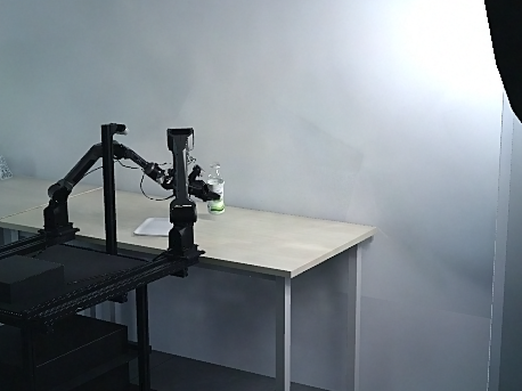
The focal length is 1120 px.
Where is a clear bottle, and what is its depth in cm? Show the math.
Position in the image: (217, 205)
Edge pixels: (215, 161), (215, 215)
Size in pixels = 215 - 161 = 54 px
True size ~ 22.5 cm
Depth = focal length * true size / size in pixels = 1120 * 22.5 / 54 = 466.7 cm
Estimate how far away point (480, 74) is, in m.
4.12
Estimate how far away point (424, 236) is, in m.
4.39
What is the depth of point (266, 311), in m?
4.88
